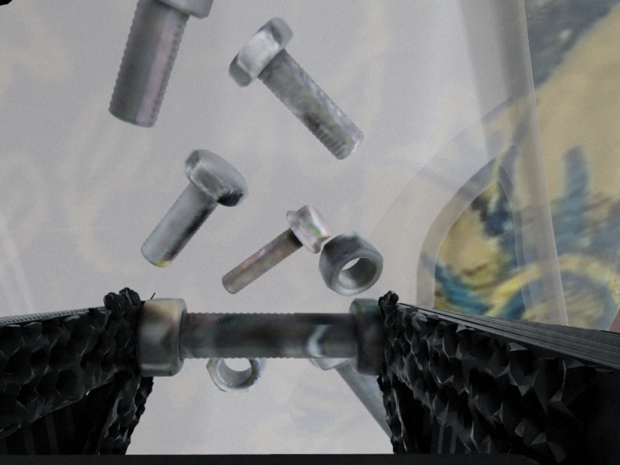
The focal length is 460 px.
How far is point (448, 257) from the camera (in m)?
0.133
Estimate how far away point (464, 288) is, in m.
0.134
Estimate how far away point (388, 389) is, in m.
0.091
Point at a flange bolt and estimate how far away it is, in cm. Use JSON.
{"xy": [306, 229], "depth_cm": 12.0}
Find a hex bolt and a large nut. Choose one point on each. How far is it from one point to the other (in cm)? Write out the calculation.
Hex bolt: at (316, 113), depth: about 11.6 cm
Large nut: at (342, 244), depth: about 12.3 cm
Offset in the image plane: about 3.4 cm
Depth offset = 12.3 - 11.6 = 0.7 cm
Distance = sqrt(offset in the image plane^2 + depth offset^2) = sqrt(3.4^2 + 0.7^2) = 3.5 cm
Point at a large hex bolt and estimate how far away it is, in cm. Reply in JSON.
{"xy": [131, 95], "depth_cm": 11.3}
